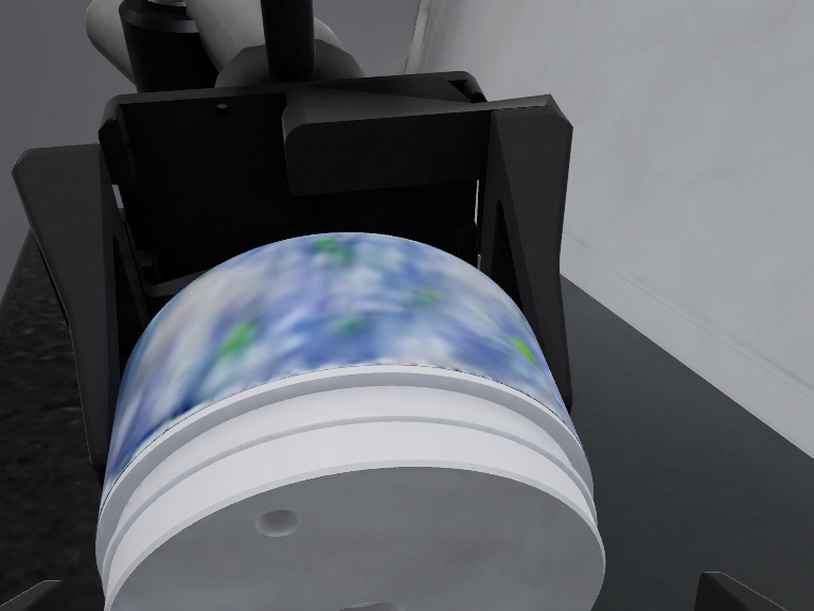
How far is the point at (x=264, y=149) in front of your fingers, counting only the gripper's forward direction?
12.9cm.
State the lateral offset of the point at (x=286, y=39) with respect to the gripper tips.
Left by 2.7cm.
How far off is the point at (x=470, y=589) from the hand's fingertips?
2.0cm.
The point at (x=286, y=39): how far in front of the fingers, along the direction the hand points?
13.7cm.
